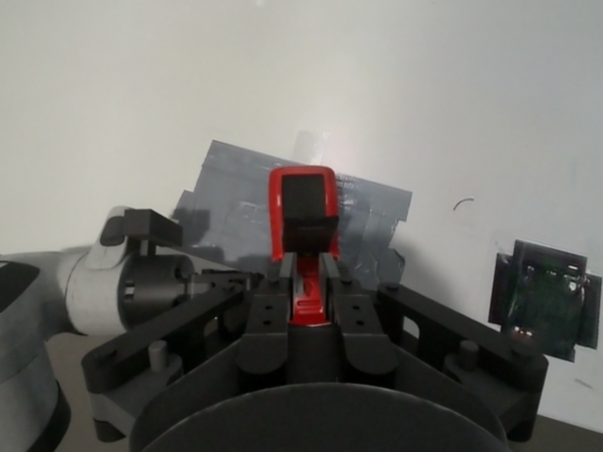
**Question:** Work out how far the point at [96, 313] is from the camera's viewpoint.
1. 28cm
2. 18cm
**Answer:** 1

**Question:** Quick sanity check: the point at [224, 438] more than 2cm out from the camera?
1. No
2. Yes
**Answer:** 2

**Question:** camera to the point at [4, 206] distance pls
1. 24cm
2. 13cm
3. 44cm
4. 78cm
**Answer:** 3

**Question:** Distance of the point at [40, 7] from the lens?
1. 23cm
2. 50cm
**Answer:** 2

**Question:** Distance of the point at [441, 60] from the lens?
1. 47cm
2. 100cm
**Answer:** 1

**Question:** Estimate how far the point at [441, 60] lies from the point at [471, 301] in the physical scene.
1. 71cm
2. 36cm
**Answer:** 2

